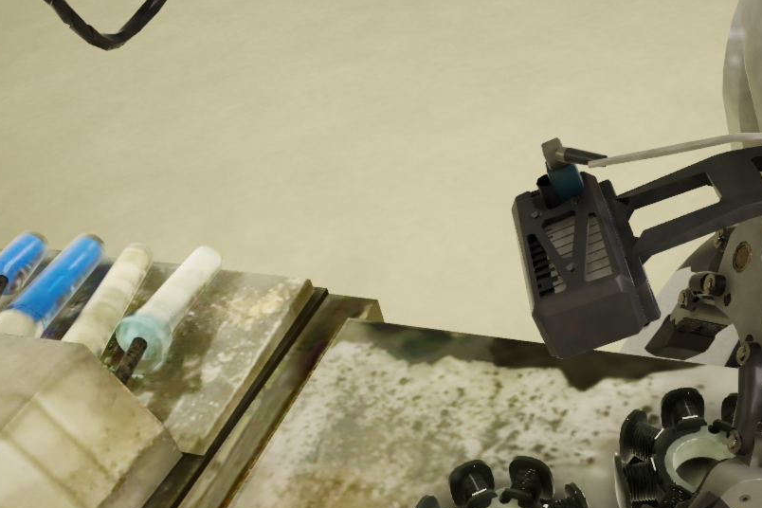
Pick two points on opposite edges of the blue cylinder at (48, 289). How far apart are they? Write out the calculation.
Actual size ≈ 2.6 cm
Edge pixels: (36, 277), (64, 305)
Size in the image = √((64 − 36)² + (305 − 277)²) = 40 px
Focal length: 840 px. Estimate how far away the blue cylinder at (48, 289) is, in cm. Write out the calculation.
Distance from the camera = focal length × actual size ÷ size in the image = 840 × 2.6 ÷ 40 = 54.6 cm
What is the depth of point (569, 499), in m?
0.382
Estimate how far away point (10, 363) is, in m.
0.441
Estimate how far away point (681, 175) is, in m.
0.286
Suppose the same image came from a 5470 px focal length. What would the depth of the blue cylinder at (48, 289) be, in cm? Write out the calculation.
Distance from the camera = focal length × actual size ÷ size in the image = 5470 × 2.6 ÷ 40 = 355.6 cm
